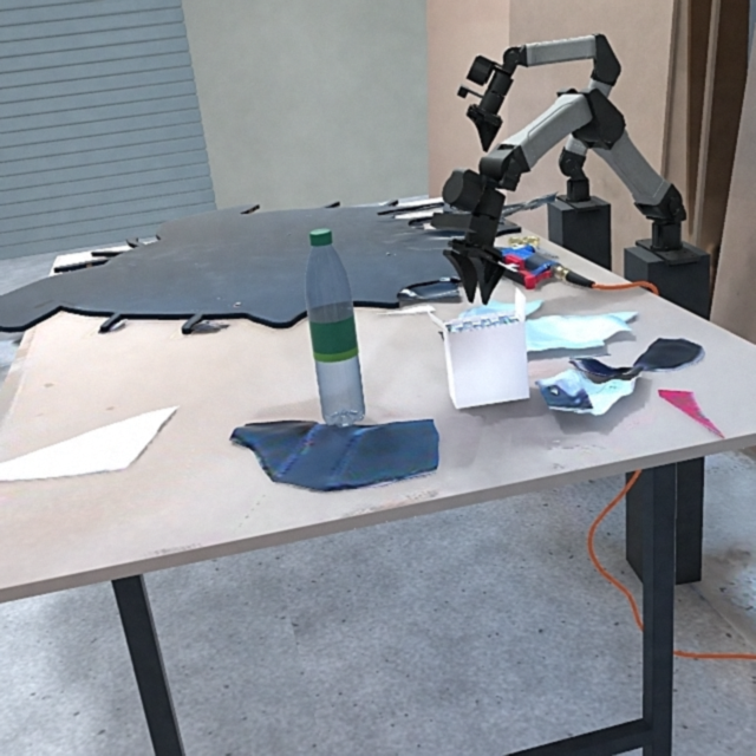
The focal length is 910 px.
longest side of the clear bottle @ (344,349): 26 centimetres
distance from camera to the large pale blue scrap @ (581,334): 157 centimetres
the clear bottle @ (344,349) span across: 7 centimetres
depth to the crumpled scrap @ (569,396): 127 centimetres
